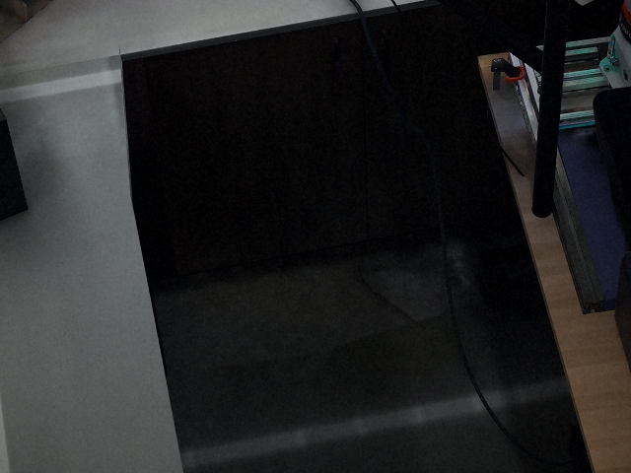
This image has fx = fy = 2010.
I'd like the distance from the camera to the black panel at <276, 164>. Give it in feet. Roughly 14.1 feet.
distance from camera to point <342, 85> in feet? Roughly 13.6 feet.
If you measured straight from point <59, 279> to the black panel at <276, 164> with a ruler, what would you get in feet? Roughly 2.7 feet.
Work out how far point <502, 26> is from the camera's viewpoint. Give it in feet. Roughly 11.5 feet.
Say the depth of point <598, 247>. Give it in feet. Roughly 12.0 feet.
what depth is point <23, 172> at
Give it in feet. Roughly 12.3 feet.
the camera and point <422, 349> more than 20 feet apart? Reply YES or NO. NO.
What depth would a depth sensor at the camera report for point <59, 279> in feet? Roughly 11.8 feet.
